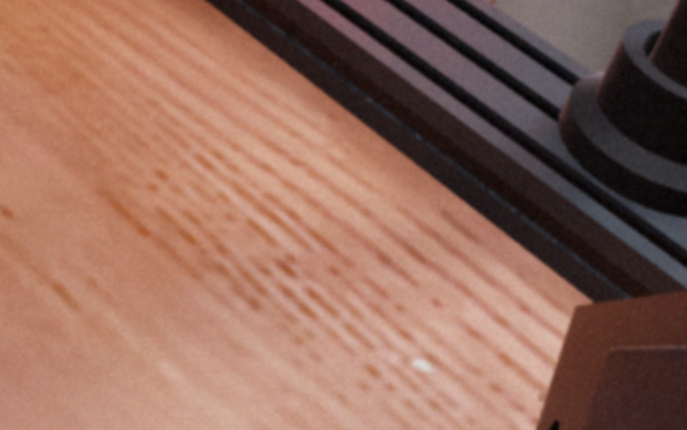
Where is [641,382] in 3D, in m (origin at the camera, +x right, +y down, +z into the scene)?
(0.016, 0.009, 0.076)

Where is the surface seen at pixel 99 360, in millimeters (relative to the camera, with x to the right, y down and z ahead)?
(-53, 32, 303)

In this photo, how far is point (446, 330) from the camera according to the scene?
34.4 centimetres

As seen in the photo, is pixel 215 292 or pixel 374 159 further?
pixel 374 159

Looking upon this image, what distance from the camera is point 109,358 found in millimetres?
304

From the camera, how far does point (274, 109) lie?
0.395 m

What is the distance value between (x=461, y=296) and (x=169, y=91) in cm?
10.0

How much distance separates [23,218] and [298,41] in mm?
115

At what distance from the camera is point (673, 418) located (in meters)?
0.069

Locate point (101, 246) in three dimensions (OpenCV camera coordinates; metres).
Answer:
(-0.058, 0.008, 0.330)

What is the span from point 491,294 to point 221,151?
79 mm

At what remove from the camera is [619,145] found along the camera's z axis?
0.370m

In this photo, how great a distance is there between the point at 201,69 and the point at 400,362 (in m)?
0.116

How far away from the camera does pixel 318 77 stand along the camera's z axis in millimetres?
407

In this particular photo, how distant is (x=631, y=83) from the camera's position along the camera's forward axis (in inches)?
14.43

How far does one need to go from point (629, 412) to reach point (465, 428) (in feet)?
0.811

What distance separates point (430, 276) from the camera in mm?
358

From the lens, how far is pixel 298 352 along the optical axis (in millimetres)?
323
